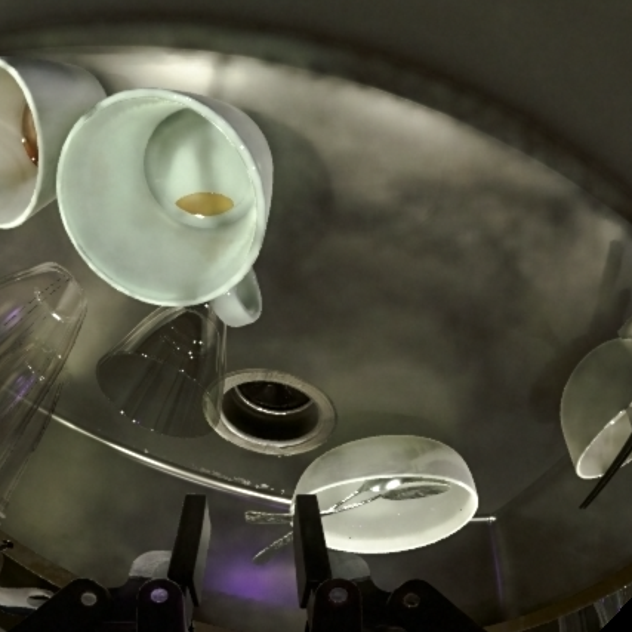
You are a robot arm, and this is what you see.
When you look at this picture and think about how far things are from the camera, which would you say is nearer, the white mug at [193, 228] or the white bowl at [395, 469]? The white mug.
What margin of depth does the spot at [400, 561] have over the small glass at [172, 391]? 11.5 centimeters.
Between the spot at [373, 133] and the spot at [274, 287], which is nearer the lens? The spot at [373, 133].
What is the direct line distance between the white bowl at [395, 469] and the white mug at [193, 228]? 20.5 centimeters.
